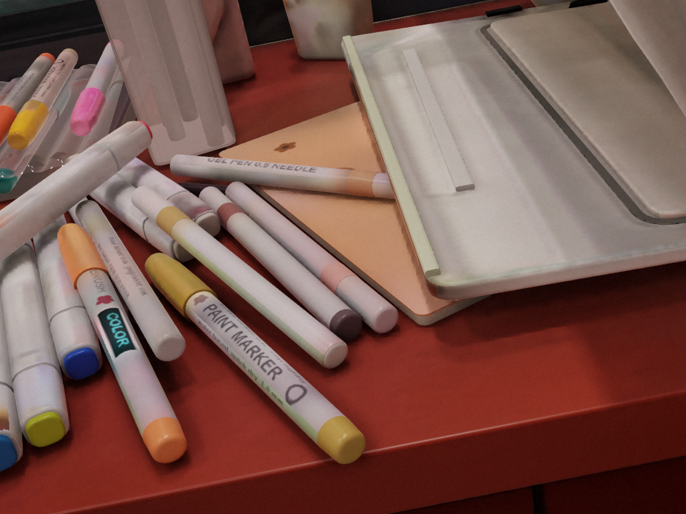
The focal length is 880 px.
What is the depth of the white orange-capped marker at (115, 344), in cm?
27.7
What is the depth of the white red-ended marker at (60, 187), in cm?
36.1
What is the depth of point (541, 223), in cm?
28.8
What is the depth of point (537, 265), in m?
0.268
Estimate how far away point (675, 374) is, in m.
0.248
